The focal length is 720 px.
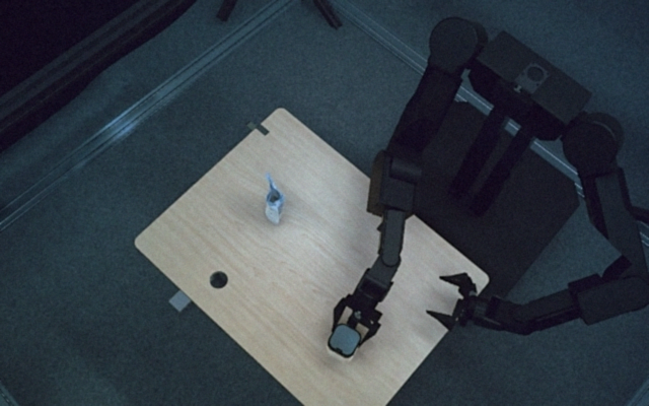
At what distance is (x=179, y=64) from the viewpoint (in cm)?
296.6

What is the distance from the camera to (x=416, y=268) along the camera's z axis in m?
2.010

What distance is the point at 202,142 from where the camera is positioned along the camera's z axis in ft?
9.284

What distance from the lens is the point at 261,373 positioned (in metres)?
2.490

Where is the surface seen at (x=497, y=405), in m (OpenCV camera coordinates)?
(0.594, 0.695, 2.490)

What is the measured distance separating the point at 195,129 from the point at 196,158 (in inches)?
5.11

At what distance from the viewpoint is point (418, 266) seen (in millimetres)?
2013

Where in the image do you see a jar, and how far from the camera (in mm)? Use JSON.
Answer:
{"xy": [341, 334], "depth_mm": 1836}

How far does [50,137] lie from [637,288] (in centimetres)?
215.5

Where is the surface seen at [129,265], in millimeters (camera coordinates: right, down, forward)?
(-705, 225, 2617)

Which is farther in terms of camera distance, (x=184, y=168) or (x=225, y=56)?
(x=225, y=56)

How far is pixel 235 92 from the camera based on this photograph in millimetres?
2927

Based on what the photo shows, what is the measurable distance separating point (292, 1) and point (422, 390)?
66.52 inches

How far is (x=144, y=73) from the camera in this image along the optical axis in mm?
2940

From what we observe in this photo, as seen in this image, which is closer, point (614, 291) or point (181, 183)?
point (614, 291)

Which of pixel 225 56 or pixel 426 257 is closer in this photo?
pixel 426 257

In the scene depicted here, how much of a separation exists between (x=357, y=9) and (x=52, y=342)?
1798 millimetres

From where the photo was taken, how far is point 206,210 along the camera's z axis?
6.708ft
